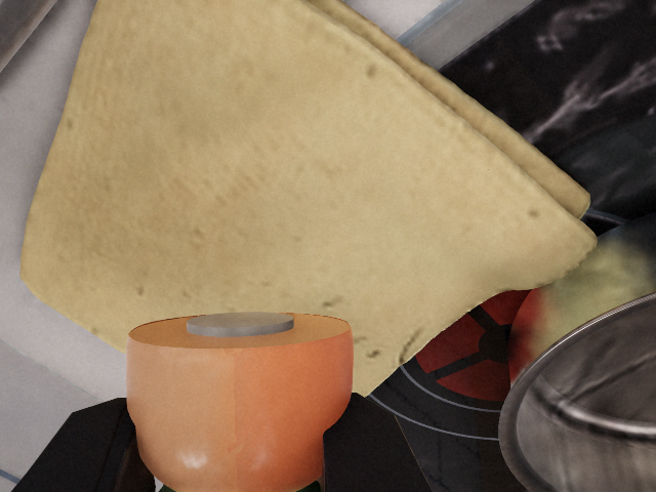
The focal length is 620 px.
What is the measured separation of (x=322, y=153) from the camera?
124mm

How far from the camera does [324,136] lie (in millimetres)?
121

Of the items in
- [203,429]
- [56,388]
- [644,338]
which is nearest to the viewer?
[203,429]

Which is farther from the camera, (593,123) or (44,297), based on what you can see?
(44,297)

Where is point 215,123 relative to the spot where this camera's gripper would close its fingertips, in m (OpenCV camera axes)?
(-0.008, -0.060, 0.017)

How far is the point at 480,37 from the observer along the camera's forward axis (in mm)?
114

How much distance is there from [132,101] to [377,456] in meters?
0.083

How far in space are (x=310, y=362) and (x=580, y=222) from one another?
67 millimetres

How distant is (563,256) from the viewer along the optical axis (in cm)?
13.1

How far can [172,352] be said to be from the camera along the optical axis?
89 mm

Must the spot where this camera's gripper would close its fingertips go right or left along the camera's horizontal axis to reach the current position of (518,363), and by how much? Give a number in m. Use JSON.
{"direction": "right", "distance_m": 0.058}

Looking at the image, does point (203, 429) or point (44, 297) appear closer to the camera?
point (203, 429)

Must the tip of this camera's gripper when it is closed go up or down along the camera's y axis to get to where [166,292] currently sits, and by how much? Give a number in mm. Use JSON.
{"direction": "up", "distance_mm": 24}

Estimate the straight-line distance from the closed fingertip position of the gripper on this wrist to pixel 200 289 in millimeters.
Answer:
56

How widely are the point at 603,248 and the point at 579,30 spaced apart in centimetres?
4.6

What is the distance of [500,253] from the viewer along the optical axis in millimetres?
134

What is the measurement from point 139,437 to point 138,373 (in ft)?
0.033

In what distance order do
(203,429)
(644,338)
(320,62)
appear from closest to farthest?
(203,429) → (320,62) → (644,338)

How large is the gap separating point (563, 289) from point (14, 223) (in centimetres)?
13.6

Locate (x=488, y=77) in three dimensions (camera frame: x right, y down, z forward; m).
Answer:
(0.030, -0.032, 0.119)

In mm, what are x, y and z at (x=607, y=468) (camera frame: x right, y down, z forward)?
(77, 61, 174)

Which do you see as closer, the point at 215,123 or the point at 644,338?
the point at 215,123

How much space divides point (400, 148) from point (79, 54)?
0.217 feet

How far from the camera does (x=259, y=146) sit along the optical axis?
0.411 feet

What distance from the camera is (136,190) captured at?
13.8 cm

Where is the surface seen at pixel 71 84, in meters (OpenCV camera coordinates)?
(-0.053, -0.033, 0.127)

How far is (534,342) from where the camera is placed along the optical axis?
137mm
